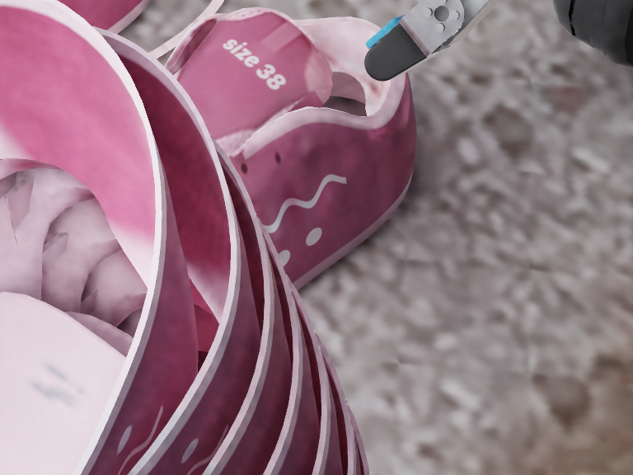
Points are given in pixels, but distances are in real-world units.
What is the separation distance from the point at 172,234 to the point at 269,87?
0.330 meters

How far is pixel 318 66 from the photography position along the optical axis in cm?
93.3

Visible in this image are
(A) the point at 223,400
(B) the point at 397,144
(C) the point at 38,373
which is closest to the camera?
(A) the point at 223,400

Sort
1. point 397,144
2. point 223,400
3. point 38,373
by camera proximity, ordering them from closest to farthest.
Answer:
1. point 223,400
2. point 38,373
3. point 397,144

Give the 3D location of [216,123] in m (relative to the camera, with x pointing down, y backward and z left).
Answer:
(-0.051, -0.926, 0.045)

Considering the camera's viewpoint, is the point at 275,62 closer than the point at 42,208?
No

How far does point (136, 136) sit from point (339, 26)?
390mm

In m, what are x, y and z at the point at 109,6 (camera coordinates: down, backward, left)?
(-0.120, -1.068, 0.108)

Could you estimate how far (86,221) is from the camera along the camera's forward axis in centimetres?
69.0

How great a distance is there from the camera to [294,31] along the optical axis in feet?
3.088

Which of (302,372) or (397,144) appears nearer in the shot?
(302,372)

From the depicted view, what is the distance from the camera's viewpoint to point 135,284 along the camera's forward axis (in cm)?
70.5

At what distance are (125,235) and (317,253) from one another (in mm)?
355

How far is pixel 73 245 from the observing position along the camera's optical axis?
0.696m

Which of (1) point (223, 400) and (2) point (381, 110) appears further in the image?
(2) point (381, 110)

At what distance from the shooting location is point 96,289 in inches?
27.96

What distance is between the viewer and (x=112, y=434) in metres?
0.573

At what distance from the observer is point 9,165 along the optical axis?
66.1 cm

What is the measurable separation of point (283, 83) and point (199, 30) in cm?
5.2

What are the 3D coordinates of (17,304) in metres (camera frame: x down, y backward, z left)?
(0.022, -0.675, 0.098)

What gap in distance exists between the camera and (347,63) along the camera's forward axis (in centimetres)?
101.1

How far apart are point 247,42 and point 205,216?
303mm

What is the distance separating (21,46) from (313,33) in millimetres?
375
